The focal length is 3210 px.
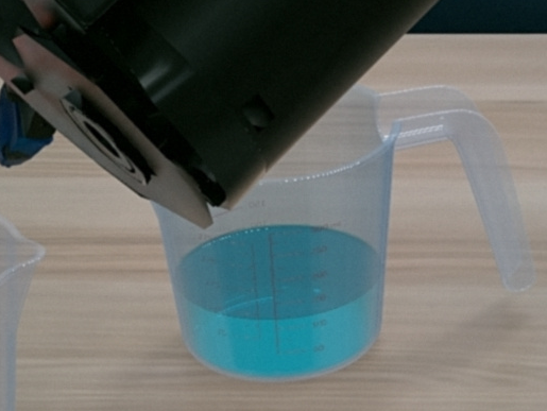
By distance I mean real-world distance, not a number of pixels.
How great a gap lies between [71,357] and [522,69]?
30.6cm

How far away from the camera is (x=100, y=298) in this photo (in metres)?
1.226

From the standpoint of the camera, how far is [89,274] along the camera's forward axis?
1.245 meters

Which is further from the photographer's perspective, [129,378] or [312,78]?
[129,378]

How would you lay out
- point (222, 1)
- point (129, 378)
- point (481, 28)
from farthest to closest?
point (481, 28)
point (129, 378)
point (222, 1)

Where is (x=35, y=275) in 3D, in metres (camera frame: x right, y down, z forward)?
(-0.093, 0.027, 1.247)

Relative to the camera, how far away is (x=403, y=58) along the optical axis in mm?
1419

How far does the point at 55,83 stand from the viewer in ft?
2.192

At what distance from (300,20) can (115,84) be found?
4.1 cm

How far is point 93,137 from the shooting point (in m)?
0.664

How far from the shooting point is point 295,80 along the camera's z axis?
64.4 cm

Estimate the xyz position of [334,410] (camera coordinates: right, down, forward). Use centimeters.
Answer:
(2.1, 7.3, 113.7)

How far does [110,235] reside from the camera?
1.276m

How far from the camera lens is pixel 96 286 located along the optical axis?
4.055 feet

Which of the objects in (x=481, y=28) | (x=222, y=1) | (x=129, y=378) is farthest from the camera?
(x=481, y=28)

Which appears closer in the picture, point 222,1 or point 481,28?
point 222,1

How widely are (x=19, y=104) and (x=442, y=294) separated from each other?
277 mm

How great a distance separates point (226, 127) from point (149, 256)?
2.036ft

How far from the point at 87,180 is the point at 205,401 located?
0.201 metres

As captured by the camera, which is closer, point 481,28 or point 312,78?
point 312,78

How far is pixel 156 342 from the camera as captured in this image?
1.191 m

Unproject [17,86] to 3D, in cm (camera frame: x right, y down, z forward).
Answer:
(-5.5, -2.6, 68.9)

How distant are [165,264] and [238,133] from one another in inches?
24.04
